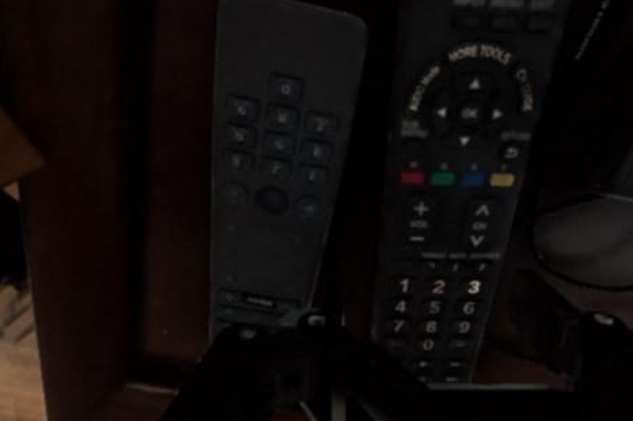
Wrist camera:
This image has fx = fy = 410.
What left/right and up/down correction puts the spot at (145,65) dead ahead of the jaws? 106 mm to the left, then 84 mm up
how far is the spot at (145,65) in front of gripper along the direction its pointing Roughly 11 mm
